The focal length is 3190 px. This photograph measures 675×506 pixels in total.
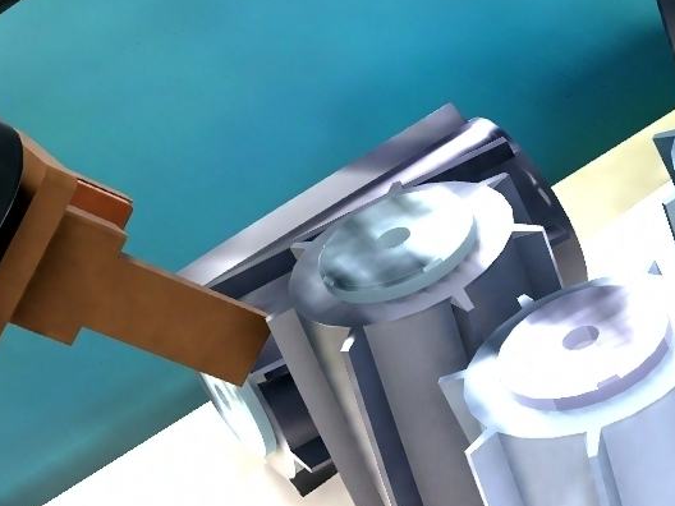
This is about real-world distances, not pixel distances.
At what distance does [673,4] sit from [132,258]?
12.1 centimetres

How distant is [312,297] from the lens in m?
0.526

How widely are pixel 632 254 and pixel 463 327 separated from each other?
125mm

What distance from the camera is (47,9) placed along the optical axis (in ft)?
2.815

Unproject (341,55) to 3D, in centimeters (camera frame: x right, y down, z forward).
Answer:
(0.1, -4.8, 77.3)

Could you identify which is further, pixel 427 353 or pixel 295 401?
pixel 295 401

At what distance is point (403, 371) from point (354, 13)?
28.3cm

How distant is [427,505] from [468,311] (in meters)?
0.043

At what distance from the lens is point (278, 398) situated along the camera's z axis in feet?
1.902

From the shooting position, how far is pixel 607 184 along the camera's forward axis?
2.190 ft

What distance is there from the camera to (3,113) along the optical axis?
2.676 feet

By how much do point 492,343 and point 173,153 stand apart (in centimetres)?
27.8

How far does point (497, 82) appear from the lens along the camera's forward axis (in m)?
0.734

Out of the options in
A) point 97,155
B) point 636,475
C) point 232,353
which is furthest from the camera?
point 97,155

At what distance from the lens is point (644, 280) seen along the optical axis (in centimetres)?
49.4

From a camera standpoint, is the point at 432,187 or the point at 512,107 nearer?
the point at 432,187

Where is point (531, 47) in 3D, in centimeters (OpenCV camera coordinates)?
(4.5, -4.8, 74.1)

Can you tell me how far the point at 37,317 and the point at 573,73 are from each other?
22.7cm

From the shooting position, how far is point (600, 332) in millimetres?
481

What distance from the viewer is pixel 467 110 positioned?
0.728 m

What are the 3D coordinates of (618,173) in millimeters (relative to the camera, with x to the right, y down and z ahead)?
(59, -17, 670)

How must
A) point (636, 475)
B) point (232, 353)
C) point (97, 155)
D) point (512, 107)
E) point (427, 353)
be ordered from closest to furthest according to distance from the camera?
point (636, 475) → point (427, 353) → point (232, 353) → point (512, 107) → point (97, 155)

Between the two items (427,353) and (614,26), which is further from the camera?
(614,26)
